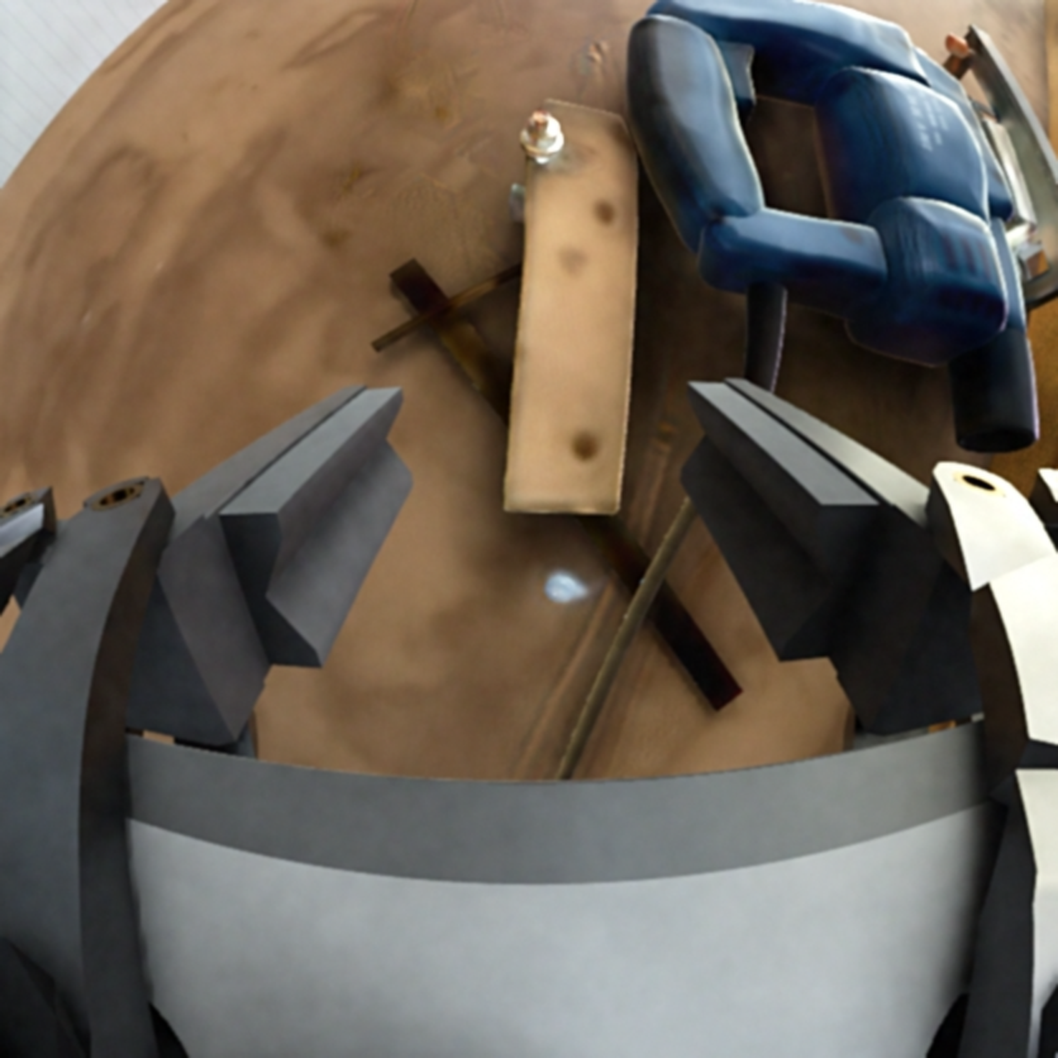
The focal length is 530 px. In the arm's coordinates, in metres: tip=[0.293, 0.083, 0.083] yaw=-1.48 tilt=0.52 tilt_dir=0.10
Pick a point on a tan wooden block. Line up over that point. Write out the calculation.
Tan wooden block: pixel (566, 215)
Spot straight below the gripper: (546, 460)
Offset right in the image ≈ 0.008 m
Offset up in the image ≈ 0.078 m
Image right, in the arm's axes = (cos(yaw), sin(yaw)) = (cos(-1.48), sin(-1.48)) = (0.091, -0.996)
Image up, in the arm's axes = (-sin(yaw), cos(yaw)) = (0.996, 0.091)
Move = offset right * image right + offset up * image up = 0.008 * (0.091, -0.996) + 0.078 * (0.996, 0.091) = (0.078, -0.001) m
Target = tip + move = (0.293, 0.083) + (0.078, -0.001) = (0.371, 0.082) m
Length of the move = sqrt(0.078^2 + (-0.001)^2) = 0.078 m
Lined up to begin with (within 0.02 m)? 0.078 >= 0.02, so no
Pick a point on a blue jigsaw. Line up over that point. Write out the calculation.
Blue jigsaw: pixel (896, 189)
Spot straight below the gripper: (546, 460)
Offset right in the image ≈ 0.114 m
Offset up in the image ≈ 0.086 m
Image right, in the arm's axes = (cos(yaw), sin(yaw)) = (cos(-1.48), sin(-1.48)) = (0.091, -0.996)
Image up, in the arm's axes = (-sin(yaw), cos(yaw)) = (0.996, 0.091)
Move = offset right * image right + offset up * image up = 0.114 * (0.091, -0.996) + 0.086 * (0.996, 0.091) = (0.096, -0.106) m
Target = tip + move = (0.293, 0.083) + (0.096, -0.106) = (0.389, -0.023) m
Length of the move = sqrt(0.096^2 + (-0.106)^2) = 0.143 m
Lined up to begin with (within 0.02 m)? 0.143 >= 0.02, so no
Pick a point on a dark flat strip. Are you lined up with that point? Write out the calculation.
Dark flat strip: pixel (723, 685)
Spot straight below the gripper: (546, 460)
Offset right in the image ≈ 0.058 m
Offset up in the image ≈ -0.072 m
Image right, in the arm's axes = (cos(yaw), sin(yaw)) = (cos(-1.48), sin(-1.48)) = (0.091, -0.996)
Image up, in the arm's axes = (-sin(yaw), cos(yaw)) = (0.996, 0.091)
Move = offset right * image right + offset up * image up = 0.058 * (0.091, -0.996) + (-0.072) * (0.996, 0.091) = (-0.066, -0.064) m
Target = tip + move = (0.293, 0.083) + (-0.066, -0.064) = (0.227, 0.019) m
Length of the move = sqrt((-0.066)^2 + (-0.064)^2) = 0.092 m
Lined up (within 0.02 m)? 0.092 >= 0.02, so no
